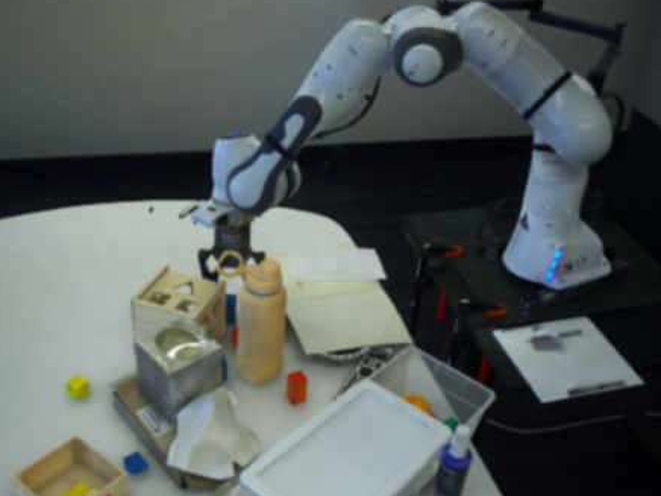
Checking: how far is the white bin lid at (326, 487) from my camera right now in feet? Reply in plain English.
Depth: 4.5 feet.
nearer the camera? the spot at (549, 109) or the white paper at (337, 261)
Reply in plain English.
The spot at (549, 109), I think.
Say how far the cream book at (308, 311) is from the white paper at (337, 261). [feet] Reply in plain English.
Looks like 0.7 feet.
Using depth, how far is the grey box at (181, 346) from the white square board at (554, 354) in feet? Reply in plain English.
They're about 2.3 feet apart.
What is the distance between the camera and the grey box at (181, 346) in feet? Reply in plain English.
5.0 feet.
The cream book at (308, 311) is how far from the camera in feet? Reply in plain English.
Estimated at 6.1 feet.
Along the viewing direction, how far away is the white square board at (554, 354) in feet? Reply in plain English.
5.4 feet, roughly.
